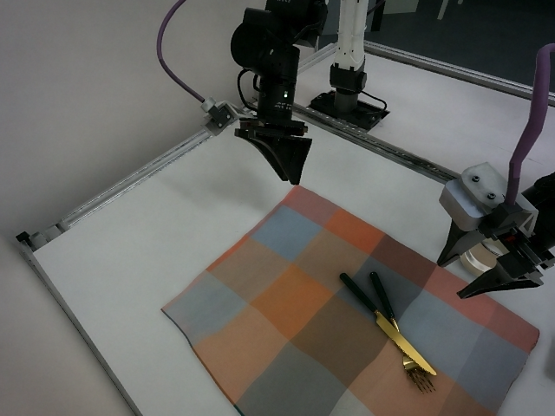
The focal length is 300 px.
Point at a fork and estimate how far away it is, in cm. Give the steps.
Position in the image: (381, 294)
Edge pixels: (372, 272), (399, 332)
Span in the image = √((399 − 372)² + (332 − 272)²) = 66 px
Real span ≈ 10.5 cm
Depth = focal length × real span / span in the image = 300 × 10.5 / 66 = 47.7 cm
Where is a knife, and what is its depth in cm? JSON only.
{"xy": [398, 340], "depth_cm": 45.9}
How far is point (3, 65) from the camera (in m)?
0.502
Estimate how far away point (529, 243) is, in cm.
26.2
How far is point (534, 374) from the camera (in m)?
0.433
